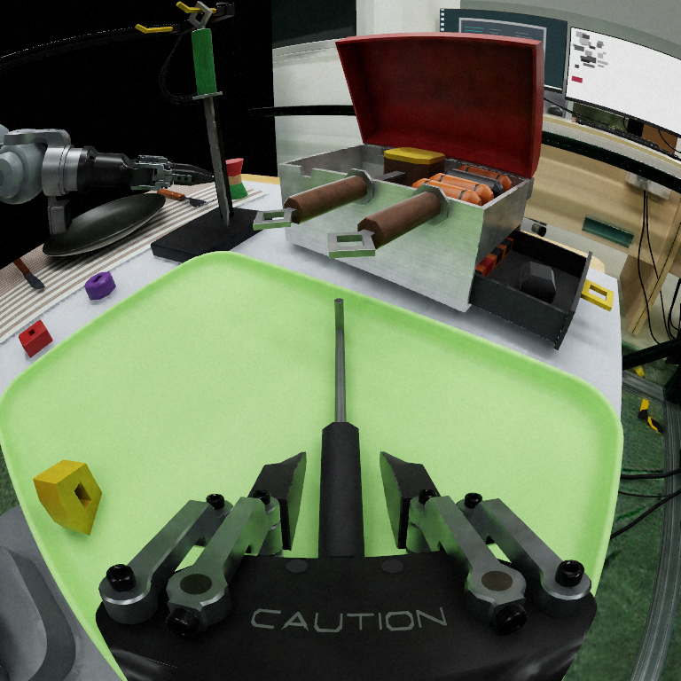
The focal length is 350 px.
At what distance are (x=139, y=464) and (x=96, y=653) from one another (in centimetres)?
46.1

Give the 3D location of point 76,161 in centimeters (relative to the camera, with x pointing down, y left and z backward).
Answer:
(-23.5, 34.7, -33.3)

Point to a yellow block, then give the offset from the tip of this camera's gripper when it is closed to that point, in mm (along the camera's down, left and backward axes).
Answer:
[58,492], offset (15, 130, 44)

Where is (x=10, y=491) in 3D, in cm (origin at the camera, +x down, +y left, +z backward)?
(46.8, 102.3, -68.2)

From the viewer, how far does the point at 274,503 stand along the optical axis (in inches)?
3.64

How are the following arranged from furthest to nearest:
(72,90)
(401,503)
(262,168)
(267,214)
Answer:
(262,168) > (72,90) > (267,214) > (401,503)

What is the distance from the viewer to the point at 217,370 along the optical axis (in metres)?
0.220

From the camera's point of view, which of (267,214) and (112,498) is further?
(267,214)

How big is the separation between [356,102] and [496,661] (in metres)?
0.431

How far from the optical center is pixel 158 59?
1.018 metres

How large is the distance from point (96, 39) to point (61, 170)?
3.215 ft

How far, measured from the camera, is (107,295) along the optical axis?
304 millimetres

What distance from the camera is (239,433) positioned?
7.23 inches

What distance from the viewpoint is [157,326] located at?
0.845ft

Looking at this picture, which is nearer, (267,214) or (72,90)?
(267,214)

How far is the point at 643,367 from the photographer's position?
1.010 metres

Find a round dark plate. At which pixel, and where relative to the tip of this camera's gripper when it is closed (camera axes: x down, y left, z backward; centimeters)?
(128, 210), offset (-27.1, 35.5, -33.1)

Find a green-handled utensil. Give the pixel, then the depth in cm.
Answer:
(209, 90), 25.3 cm

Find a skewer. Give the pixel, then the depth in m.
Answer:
(388,227), 0.181 m

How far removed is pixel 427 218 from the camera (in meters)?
0.210

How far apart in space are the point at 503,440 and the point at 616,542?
0.861 m

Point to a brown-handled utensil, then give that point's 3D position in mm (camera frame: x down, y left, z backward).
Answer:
(301, 210), at (-81, 25, -211)
